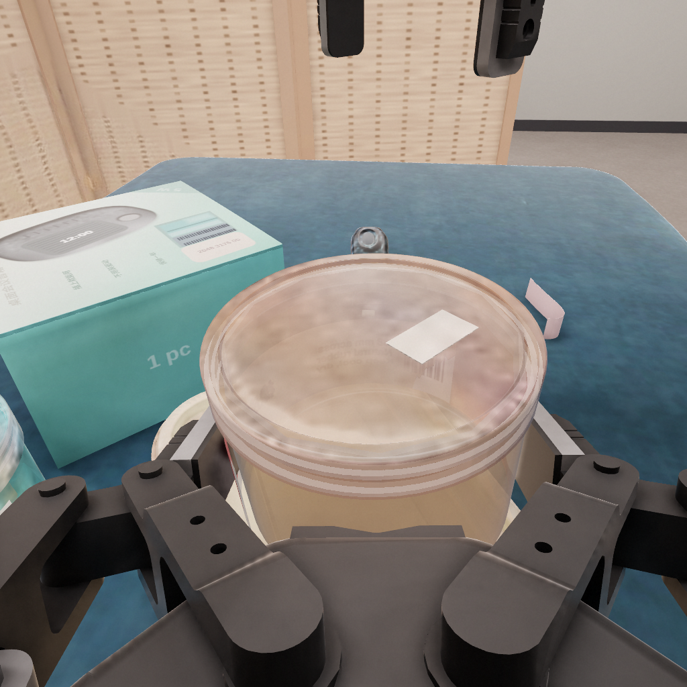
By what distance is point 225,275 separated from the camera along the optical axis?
0.30 metres

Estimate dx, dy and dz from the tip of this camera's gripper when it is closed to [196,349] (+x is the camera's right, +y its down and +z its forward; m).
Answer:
(-0.101, -0.021, 0.154)

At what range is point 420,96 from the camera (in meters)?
1.08

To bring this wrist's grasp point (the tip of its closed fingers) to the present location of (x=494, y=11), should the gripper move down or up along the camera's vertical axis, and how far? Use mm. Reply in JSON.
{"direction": "up", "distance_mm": 138}

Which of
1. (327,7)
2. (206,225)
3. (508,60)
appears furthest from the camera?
(206,225)

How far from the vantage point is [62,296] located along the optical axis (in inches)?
10.32

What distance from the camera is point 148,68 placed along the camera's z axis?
39.68 inches

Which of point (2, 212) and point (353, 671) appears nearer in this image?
point (353, 671)

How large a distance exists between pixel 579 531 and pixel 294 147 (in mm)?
1157

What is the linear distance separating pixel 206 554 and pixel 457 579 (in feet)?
0.12

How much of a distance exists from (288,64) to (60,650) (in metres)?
1.13

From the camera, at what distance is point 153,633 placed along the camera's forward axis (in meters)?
0.07

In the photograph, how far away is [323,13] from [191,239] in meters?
0.15

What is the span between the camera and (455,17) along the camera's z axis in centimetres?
99.7

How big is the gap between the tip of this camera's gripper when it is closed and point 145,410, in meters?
0.20

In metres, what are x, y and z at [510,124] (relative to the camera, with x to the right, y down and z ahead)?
(0.381, -0.499, 1.119)

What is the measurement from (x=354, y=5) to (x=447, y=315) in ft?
0.61

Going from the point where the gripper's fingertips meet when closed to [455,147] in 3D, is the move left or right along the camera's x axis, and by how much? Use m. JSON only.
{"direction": "right", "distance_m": 0.254}

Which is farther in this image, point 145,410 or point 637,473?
point 145,410

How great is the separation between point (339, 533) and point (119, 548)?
0.05 metres

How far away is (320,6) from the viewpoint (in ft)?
0.75

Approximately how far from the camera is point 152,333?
0.28 metres

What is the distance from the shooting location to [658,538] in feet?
0.32

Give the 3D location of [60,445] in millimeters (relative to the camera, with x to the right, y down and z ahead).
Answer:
(-164, 59, 283)

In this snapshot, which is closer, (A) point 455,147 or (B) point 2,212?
(B) point 2,212

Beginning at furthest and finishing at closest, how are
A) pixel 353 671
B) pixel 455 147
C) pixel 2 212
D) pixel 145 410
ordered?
1. pixel 455 147
2. pixel 2 212
3. pixel 145 410
4. pixel 353 671

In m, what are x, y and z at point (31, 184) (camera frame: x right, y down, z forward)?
(-0.641, -0.328, 1.011)
